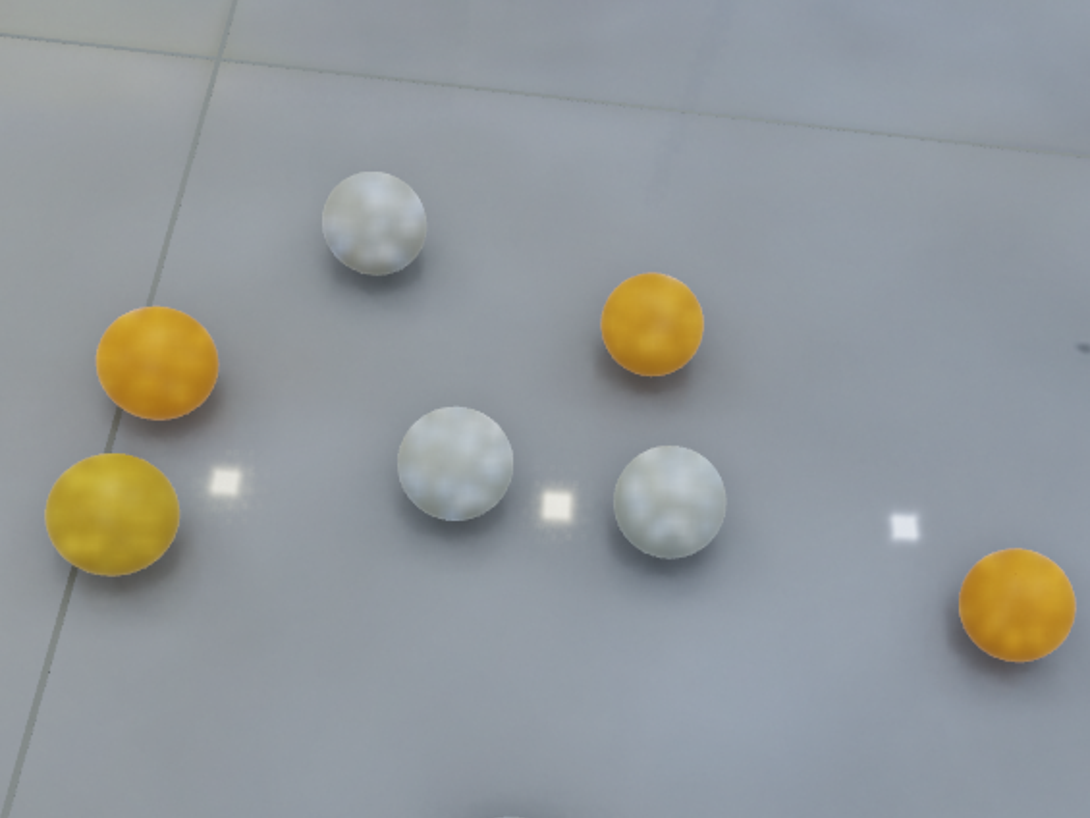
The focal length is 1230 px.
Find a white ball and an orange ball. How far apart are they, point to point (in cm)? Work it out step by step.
White ball: pixel (444, 465), depth ≈ 41.7 cm
Orange ball: pixel (170, 371), depth ≈ 42.4 cm
Offset in the image plane ≈ 10.1 cm
Depth offset = 42.4 − 41.7 = 0.7 cm
Straight-line distance = √(offset in the image plane² + depth offset²) = √(10.1² + 0.7²) = 10.1 cm
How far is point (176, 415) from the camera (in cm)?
43.9
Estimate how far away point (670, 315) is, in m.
0.466
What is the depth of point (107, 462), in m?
0.397
